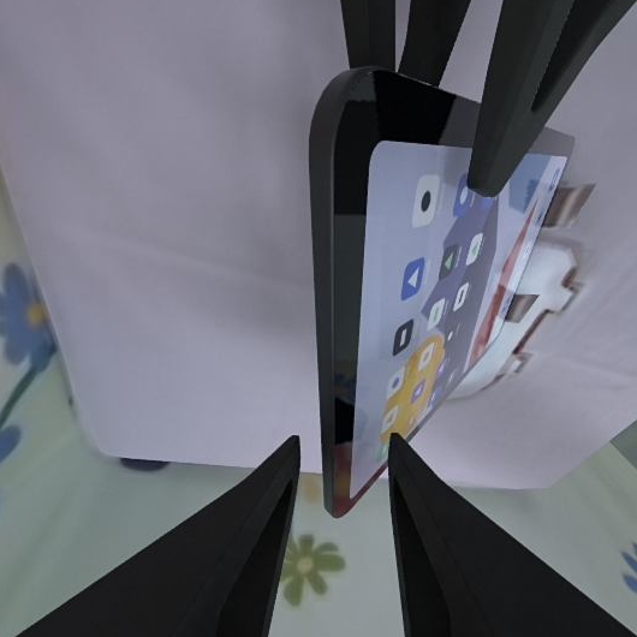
Between the surface at [257, 557] and the small tablet at [404, 210], what's the distance?

10.1cm

Is the gap between the camera and the small tablet at [404, 210] smaller than 5cm?

No

Report the depth value at the surface at [280, 488].

7.6cm

Determine whether the surface at [452, 368] or the surface at [444, 165] is closer to the camera.

The surface at [444, 165]

Tell me which of the surface at [286, 510] and the surface at [464, 293] is more distant from the lens.

The surface at [464, 293]

